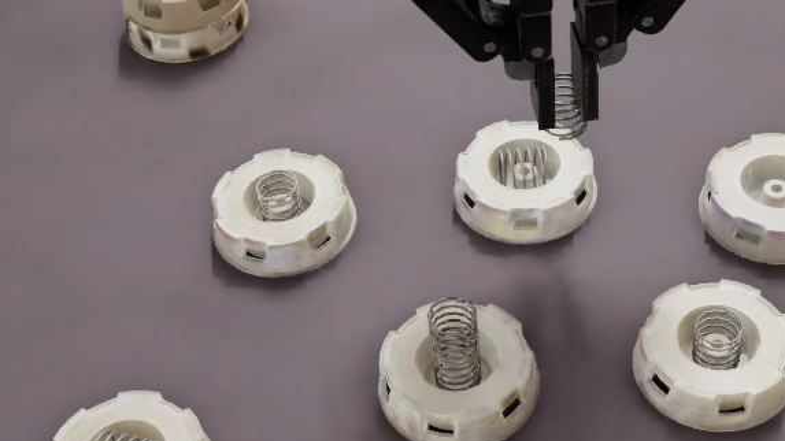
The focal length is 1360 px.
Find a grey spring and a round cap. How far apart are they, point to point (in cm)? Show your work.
Grey spring: at (477, 362), depth ≈ 53.6 cm
Round cap: at (197, 49), depth ≈ 70.1 cm
Difference in the image plane ≈ 20.3 cm
Depth difference = 70.1 − 53.6 = 16.5 cm
Total distance = √(difference in the image plane² + depth difference²) = √(20.3² + 16.5²) = 26.2 cm
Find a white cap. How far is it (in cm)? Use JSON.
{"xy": [700, 396], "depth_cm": 51.8}
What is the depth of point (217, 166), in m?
0.650
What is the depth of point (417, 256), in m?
0.601
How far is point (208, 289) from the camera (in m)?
0.597
